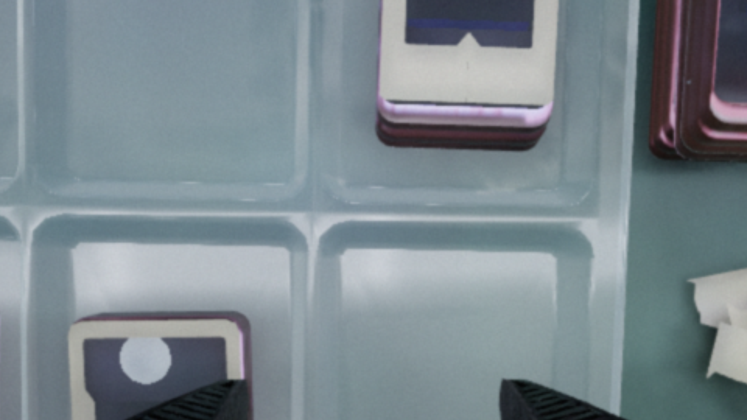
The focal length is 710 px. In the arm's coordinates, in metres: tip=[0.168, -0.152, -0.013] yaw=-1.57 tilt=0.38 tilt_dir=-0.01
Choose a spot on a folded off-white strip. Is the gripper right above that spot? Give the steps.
Folded off-white strip: at (732, 288)
Where the gripper would land: (371, 358)
Error right in the picture ≈ 0.116 m
Error up in the picture ≈ 0.022 m
Picture right, in the arm's axes = (cos(yaw), sin(yaw)) = (cos(-1.57), sin(-1.57)) = (0.001, -1.000)
Picture up, in the arm's axes = (-sin(yaw), cos(yaw)) = (1.000, 0.001)
Move = error right · picture right + error up · picture up = 0.116 · (0.001, -1.000) + 0.022 · (1.000, 0.001) = (0.022, -0.116) m
Target = tip + move = (0.168, -0.152) + (0.022, -0.116) = (0.190, -0.268) m
Distance to move = √(0.022² + (-0.116)²) = 0.118 m
Lined up (within 0.02 m)? 0.118 ≥ 0.02, so no
